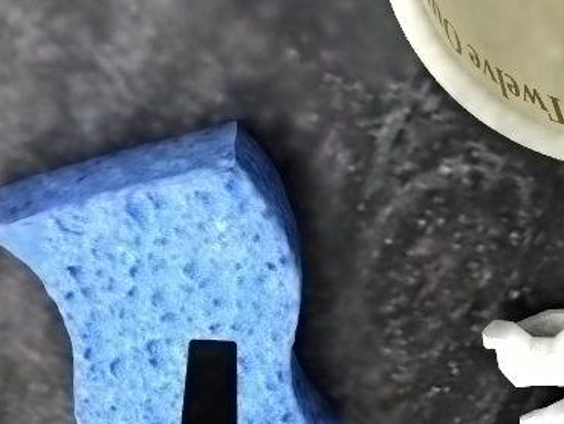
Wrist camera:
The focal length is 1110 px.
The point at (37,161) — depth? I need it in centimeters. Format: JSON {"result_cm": 30.0}
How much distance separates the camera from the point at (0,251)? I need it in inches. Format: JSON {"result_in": 12.5}
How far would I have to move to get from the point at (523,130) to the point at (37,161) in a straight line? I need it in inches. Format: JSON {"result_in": 6.6}
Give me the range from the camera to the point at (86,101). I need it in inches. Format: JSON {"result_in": 11.4}
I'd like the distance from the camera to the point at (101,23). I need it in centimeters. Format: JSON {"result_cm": 27.7}
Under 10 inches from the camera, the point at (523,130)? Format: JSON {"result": true}
